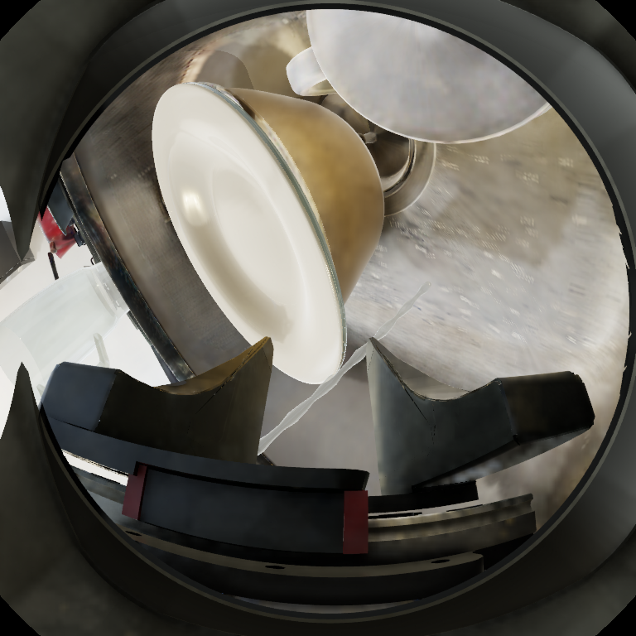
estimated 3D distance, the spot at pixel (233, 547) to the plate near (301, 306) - 155mm
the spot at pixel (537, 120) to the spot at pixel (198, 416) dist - 178mm
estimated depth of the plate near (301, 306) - 179mm
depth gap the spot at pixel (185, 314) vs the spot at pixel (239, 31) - 183mm
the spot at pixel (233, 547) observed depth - 28mm
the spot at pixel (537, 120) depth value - 85mm
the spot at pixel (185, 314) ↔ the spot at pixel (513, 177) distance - 338mm
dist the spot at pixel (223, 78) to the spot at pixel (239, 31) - 72mm
